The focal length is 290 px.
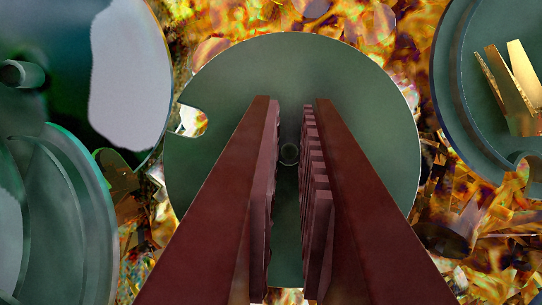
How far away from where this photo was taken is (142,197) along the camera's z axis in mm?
109

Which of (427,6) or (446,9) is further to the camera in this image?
(427,6)

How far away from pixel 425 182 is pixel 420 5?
6.9cm

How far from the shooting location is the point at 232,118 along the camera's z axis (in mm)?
87

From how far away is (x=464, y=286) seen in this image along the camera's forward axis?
104 mm

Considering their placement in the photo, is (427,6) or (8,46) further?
(427,6)

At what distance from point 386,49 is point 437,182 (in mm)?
54

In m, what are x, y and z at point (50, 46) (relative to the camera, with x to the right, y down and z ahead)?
(-0.062, -0.030, 0.081)

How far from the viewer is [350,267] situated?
30mm

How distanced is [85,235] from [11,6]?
66 millimetres

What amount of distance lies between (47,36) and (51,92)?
1.5cm

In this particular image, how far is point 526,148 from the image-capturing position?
8.7 cm

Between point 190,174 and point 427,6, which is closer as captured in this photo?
point 190,174

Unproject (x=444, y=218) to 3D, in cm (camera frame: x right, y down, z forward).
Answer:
(5.4, 2.0, 8.9)

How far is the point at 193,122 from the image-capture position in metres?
0.094

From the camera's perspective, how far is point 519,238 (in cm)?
10.7

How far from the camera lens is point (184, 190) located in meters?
0.086
